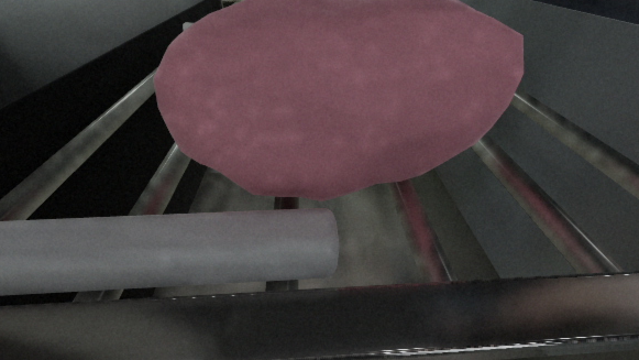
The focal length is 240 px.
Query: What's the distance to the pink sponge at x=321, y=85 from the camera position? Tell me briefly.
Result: Somewhere near 6.6 centimeters.
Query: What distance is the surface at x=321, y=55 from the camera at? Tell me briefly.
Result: It's about 6.5 centimeters away.
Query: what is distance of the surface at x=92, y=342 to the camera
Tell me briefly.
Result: 6.9 centimeters or so.
